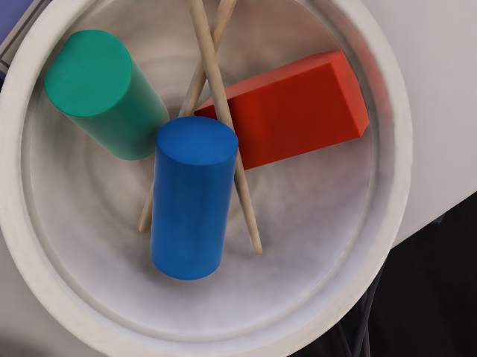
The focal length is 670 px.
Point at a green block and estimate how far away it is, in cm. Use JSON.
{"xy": [95, 102], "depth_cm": 20.8}
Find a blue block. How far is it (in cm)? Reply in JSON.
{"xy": [197, 195], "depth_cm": 23.6}
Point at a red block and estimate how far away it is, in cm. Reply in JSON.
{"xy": [279, 112], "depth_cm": 24.6}
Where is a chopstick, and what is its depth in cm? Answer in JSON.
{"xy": [215, 91], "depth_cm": 24.0}
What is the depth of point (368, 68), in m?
0.252
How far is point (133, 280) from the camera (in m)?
0.269
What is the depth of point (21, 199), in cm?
21.3
